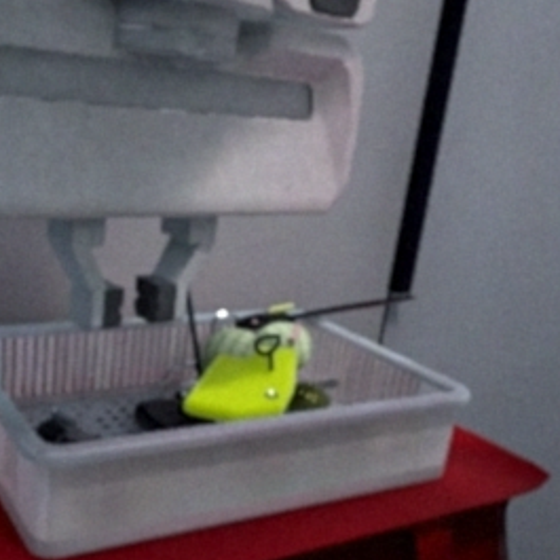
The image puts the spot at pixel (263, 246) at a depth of 55 centimeters.
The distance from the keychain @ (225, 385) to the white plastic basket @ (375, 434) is 8 centimeters.
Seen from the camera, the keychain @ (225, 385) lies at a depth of 38 centimeters.
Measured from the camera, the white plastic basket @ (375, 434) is 37 centimeters away.
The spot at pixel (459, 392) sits 40 centimeters from the camera.
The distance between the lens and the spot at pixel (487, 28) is 62 centimeters.
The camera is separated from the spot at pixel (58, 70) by 25 centimeters.
